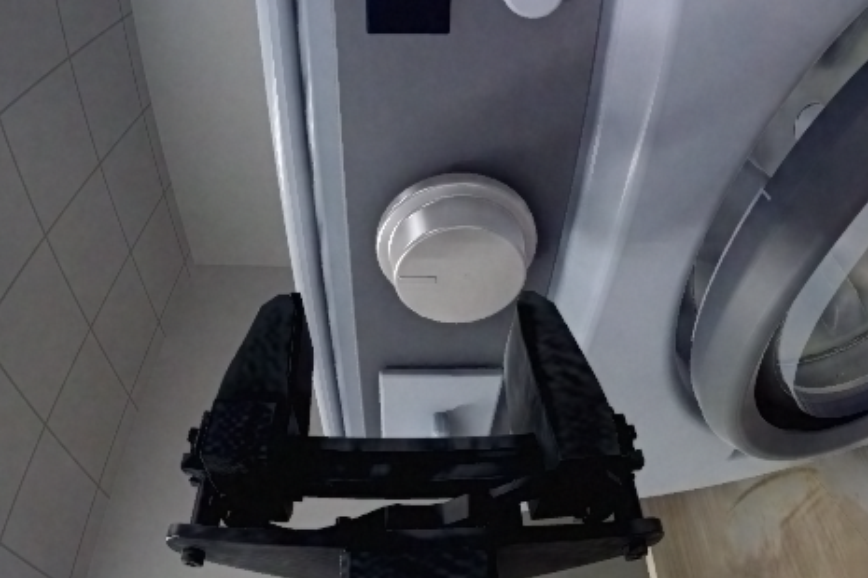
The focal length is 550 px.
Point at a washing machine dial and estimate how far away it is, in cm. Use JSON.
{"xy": [430, 252], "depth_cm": 15.1}
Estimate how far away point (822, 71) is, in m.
0.226
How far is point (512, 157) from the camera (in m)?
0.154
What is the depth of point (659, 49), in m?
0.120
